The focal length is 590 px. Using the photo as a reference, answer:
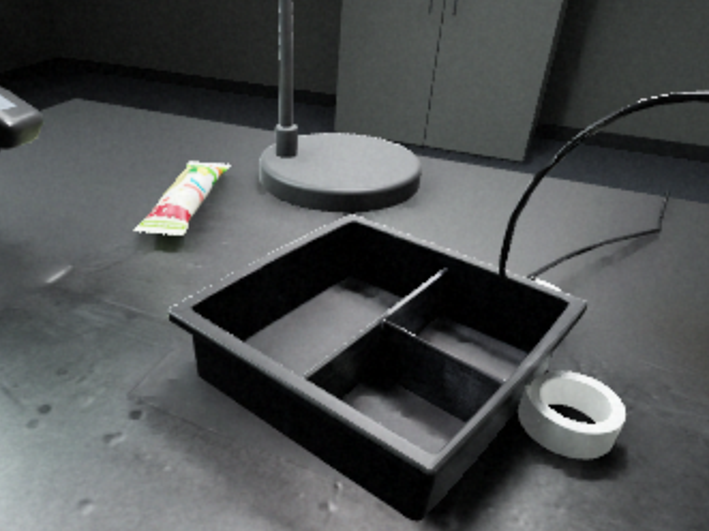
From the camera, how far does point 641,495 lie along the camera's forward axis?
0.293 meters

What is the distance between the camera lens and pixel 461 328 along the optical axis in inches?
15.62

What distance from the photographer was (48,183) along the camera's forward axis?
1.841 ft

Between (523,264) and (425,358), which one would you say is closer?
(425,358)

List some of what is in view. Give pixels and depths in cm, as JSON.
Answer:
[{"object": "white tape roll", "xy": [545, 427], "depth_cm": 31.0}, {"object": "snack bar", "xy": [170, 213], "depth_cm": 47.7}, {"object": "black tray", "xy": [414, 384], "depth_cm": 33.5}, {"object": "desk lamp", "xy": [318, 163], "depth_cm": 58.5}]

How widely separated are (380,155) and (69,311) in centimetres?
34.6

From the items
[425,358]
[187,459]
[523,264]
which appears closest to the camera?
[187,459]

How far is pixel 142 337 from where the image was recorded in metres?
0.366

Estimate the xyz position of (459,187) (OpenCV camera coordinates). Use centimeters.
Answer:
(10.1, -7.5, 61.4)

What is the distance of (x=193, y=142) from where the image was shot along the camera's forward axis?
68.3cm

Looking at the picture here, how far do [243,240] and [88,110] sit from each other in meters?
0.421

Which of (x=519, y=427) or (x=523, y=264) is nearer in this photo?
(x=519, y=427)

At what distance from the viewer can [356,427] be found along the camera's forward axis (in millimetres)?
251

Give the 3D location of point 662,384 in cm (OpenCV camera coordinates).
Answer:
(18.0, 7.2, 36.9)

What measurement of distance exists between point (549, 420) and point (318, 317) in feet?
0.514

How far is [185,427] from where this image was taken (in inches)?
11.91

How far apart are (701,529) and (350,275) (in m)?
0.257

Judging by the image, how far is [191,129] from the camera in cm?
72.2
